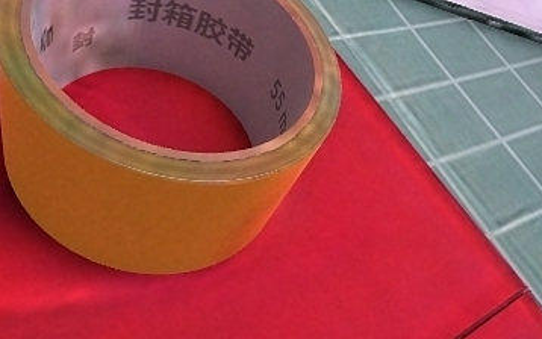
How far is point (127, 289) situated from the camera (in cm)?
15.5

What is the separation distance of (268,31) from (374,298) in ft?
0.317

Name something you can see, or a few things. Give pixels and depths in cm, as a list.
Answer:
- yellow tape roll [217, 206]: 13.3 cm

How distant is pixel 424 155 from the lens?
9.53 inches

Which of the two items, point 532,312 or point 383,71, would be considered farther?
point 383,71

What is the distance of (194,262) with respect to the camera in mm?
159

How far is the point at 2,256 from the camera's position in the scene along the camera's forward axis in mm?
148

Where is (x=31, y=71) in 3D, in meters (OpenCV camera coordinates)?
(-0.055, -0.022, 0.123)

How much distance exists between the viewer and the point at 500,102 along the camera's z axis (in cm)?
28.6

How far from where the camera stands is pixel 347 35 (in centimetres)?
27.3

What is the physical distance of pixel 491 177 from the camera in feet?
0.817

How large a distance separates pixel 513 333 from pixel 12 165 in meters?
0.179

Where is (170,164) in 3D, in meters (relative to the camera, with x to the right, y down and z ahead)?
(-0.023, -0.001, 0.122)

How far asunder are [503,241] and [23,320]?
0.186 metres

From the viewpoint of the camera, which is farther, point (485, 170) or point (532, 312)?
point (485, 170)

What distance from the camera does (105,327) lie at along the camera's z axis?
14.7 centimetres
